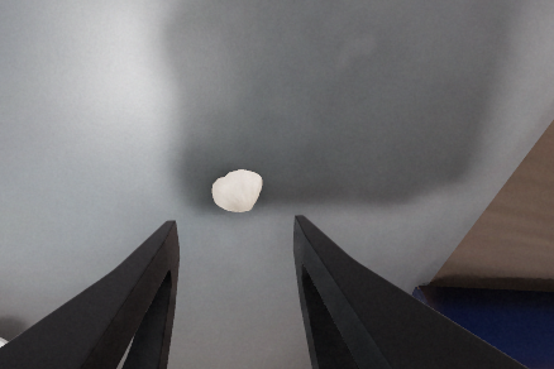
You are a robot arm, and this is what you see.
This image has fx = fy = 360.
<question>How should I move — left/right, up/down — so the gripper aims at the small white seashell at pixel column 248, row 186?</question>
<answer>Just 0.005 m to the right and 0.004 m up.</answer>
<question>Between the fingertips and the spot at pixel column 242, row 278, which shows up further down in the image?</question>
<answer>In the image, the spot at pixel column 242, row 278 appears further down.</answer>
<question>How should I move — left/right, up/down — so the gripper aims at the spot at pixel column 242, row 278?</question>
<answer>Just 0.002 m to the right and 0.049 m down.</answer>
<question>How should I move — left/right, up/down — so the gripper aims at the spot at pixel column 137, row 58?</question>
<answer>Just 0.030 m to the left and 0.050 m up.</answer>
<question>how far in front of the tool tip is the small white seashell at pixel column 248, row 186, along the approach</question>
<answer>That'd be 0.020 m.</answer>
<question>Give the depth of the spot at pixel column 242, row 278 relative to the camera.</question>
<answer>About 0.160 m from the camera.</answer>
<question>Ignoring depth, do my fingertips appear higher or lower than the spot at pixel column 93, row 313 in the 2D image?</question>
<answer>The fingertips are higher in the 2D image.</answer>
